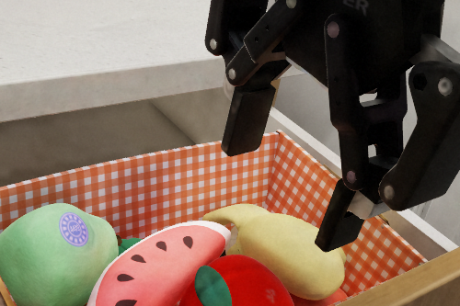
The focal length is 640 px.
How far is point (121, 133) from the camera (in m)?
0.695
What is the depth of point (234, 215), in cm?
48.9
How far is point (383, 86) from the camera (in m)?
0.255
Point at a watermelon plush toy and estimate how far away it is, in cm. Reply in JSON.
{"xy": [145, 291], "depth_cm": 40.2}
